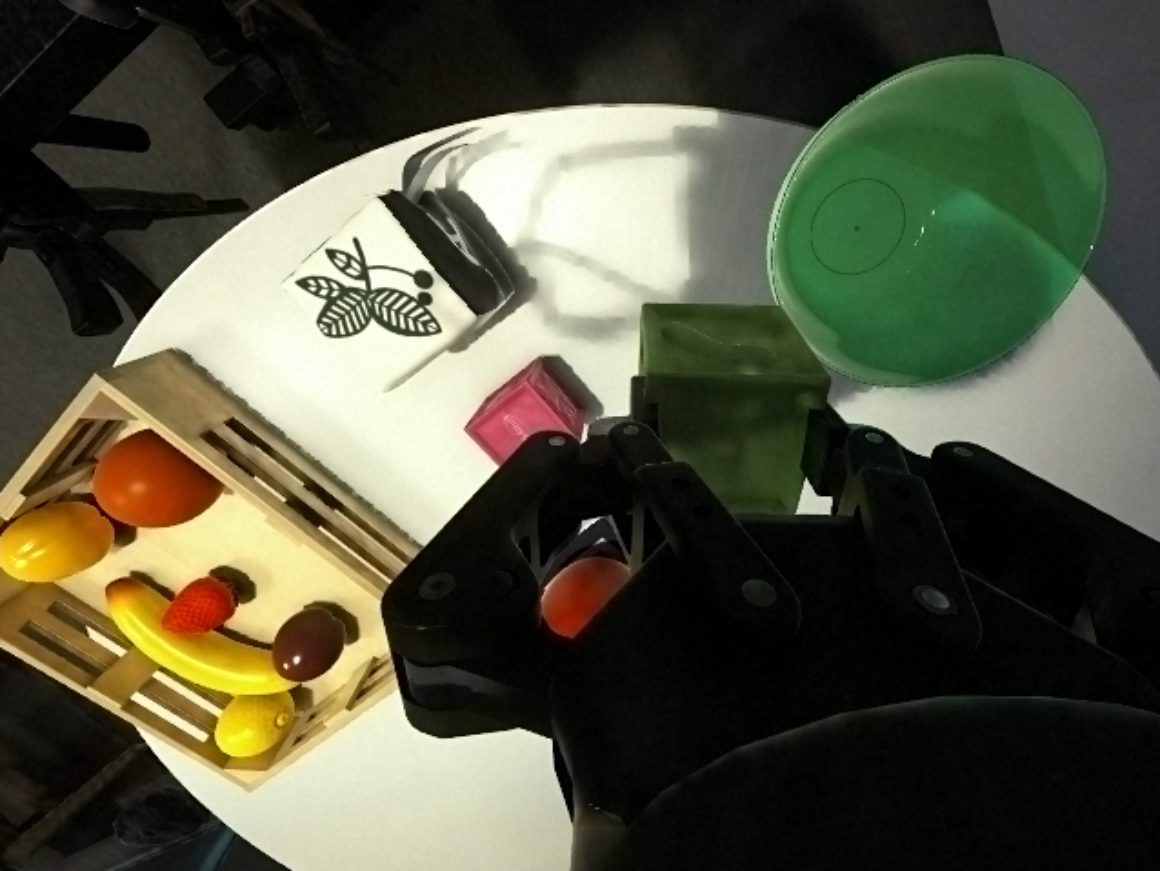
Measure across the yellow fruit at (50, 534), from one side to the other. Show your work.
Physical size ≈ 5.6 cm
Edges: (38, 507), (69, 576)
Apparent size = √((69 − 38)² + (576 − 507)²) = 76 px
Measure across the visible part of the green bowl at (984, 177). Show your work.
Physical size ≈ 14.9 cm
Edges: (852, 101), (1030, 336)
Apparent size = √((1030 − 852)² + (336 − 101)²) = 295 px
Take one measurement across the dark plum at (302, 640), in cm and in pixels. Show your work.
Physical size ≈ 5.4 cm
Edges: (284, 622), (330, 667)
Apparent size = √((330 − 284)² + (667 − 622)²) = 64 px
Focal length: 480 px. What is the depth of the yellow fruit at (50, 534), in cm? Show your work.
Distance from the camera = focal length × physical size / apparent size = 480 × 5.6 / 76 = 35.4 cm
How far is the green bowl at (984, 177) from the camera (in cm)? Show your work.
Distance from the camera = focal length × physical size / apparent size = 480 × 14.9 / 295 = 24.2 cm
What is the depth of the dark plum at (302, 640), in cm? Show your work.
Distance from the camera = focal length × physical size / apparent size = 480 × 5.4 / 64 = 40.5 cm
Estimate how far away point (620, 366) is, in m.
0.343
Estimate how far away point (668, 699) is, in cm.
6.2
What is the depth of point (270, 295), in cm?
33.1
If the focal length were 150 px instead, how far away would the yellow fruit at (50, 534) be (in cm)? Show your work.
Distance from the camera = focal length × physical size / apparent size = 150 × 5.6 / 76 = 11.1 cm
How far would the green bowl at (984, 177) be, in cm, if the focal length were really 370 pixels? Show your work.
Distance from the camera = focal length × physical size / apparent size = 370 × 14.9 / 295 = 18.7 cm
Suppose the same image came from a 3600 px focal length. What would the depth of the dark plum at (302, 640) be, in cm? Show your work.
Distance from the camera = focal length × physical size / apparent size = 3600 × 5.4 / 64 = 303.8 cm
